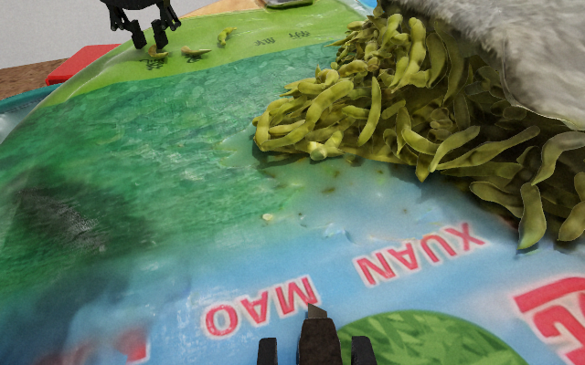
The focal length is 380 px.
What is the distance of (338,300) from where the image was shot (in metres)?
0.209

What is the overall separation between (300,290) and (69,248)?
158 millimetres

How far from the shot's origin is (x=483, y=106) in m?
0.268

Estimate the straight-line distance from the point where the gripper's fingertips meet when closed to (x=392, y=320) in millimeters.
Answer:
50

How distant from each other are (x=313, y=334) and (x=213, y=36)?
0.475 meters

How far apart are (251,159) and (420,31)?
0.526ft

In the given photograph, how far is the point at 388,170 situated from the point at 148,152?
205 mm

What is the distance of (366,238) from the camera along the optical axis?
241mm

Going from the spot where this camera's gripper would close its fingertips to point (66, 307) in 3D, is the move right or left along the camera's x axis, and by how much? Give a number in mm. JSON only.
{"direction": "left", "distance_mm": 139}

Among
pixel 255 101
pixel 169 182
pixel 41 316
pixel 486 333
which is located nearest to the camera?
pixel 486 333

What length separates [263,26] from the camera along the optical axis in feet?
1.838

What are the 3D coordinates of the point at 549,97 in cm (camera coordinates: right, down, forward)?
(14.0, -4.7, 20.7)

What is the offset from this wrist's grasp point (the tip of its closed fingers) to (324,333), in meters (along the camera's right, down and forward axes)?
(0.006, -0.005, 0.016)

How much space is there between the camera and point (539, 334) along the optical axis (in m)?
0.186

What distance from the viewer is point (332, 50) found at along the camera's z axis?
461mm

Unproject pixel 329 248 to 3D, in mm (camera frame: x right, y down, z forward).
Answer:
(23, 42, 238)

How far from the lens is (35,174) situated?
12.78 inches

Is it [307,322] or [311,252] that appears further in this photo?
[311,252]

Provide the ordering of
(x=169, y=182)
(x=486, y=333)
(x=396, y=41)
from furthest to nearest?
(x=169, y=182) > (x=396, y=41) > (x=486, y=333)

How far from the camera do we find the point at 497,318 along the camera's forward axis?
19.3 cm

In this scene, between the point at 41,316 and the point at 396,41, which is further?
the point at 396,41

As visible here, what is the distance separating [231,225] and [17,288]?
0.444 ft

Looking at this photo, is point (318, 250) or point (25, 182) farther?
point (25, 182)

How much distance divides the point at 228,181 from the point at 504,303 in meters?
0.199

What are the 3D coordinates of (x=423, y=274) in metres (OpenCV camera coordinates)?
(0.075, 0.053, 0.218)

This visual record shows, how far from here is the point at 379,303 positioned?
20.5 cm
